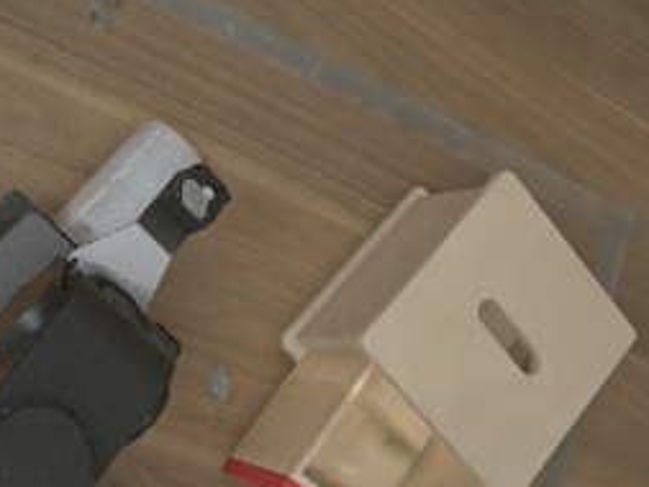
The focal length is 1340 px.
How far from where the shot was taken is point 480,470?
0.796 m

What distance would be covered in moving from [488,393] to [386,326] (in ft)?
0.271

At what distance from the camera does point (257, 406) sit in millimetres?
851

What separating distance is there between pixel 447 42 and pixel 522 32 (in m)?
0.067

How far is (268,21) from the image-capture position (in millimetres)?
867

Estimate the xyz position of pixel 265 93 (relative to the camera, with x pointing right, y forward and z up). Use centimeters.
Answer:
(-3.7, 86.4, 9.6)

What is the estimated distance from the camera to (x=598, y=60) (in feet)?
3.273

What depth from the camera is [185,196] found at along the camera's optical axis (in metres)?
0.669

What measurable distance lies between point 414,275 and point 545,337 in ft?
0.336

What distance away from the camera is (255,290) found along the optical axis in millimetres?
854

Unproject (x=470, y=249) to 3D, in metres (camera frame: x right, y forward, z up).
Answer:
(0.088, 0.800, -0.004)

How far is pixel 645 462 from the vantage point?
3.285ft

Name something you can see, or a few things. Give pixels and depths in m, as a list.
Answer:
- wooden box [516,290]: 0.815 m
- red fronted wooden drawer [316,467]: 0.857 m

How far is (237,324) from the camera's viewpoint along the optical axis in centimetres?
84.7
